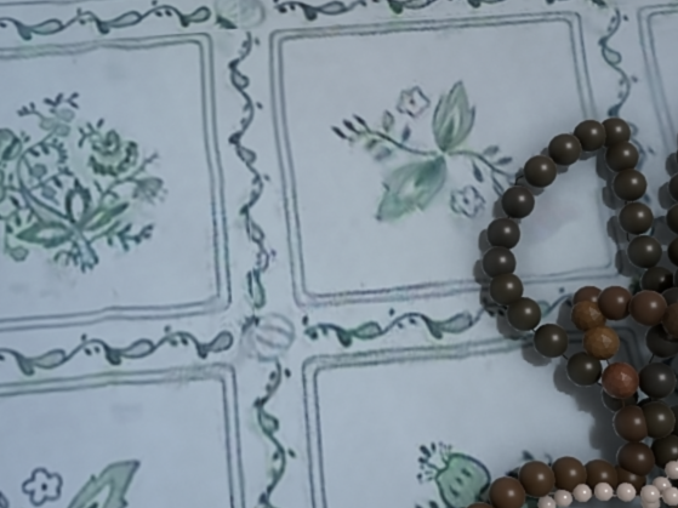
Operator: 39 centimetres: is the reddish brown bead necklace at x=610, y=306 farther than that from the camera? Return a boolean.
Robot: false
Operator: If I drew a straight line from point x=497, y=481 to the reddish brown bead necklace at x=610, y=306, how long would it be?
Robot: ~4.9 centimetres
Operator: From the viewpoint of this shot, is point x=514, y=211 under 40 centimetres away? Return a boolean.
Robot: true
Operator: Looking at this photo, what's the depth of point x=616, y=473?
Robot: ~21.6 centimetres
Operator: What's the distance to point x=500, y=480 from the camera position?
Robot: ~21.3 centimetres
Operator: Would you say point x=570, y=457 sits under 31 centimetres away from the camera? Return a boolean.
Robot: true
